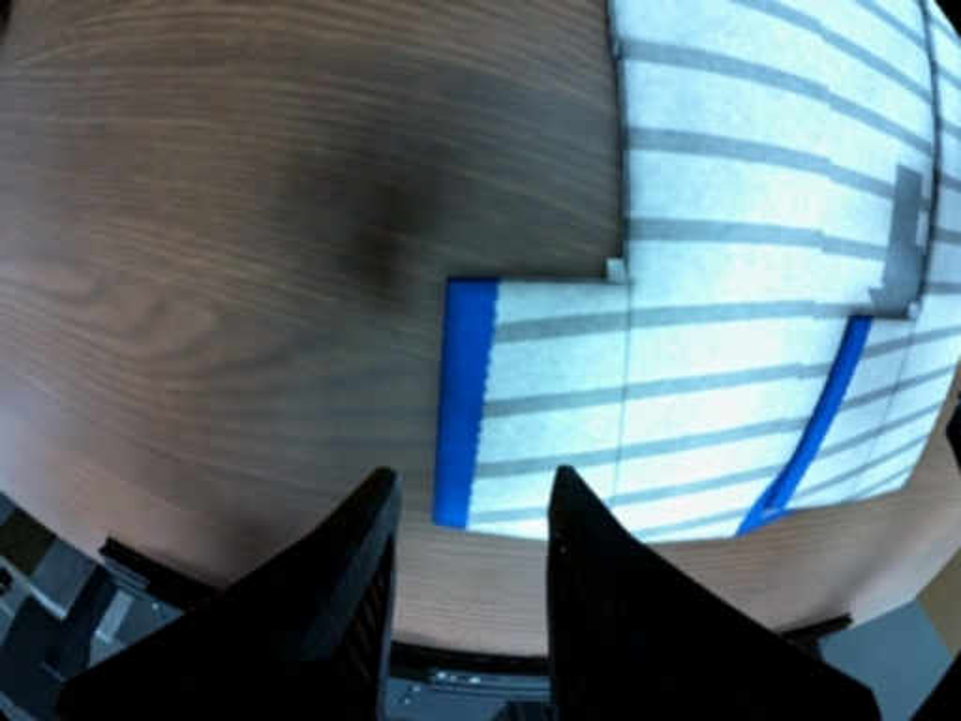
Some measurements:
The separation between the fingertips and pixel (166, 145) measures 14.3 cm.
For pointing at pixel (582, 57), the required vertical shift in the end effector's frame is up.
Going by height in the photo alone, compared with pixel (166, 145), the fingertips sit lower.
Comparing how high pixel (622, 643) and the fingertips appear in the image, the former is lower.
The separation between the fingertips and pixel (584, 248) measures 7.5 cm.
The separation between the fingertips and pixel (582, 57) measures 11.8 cm.
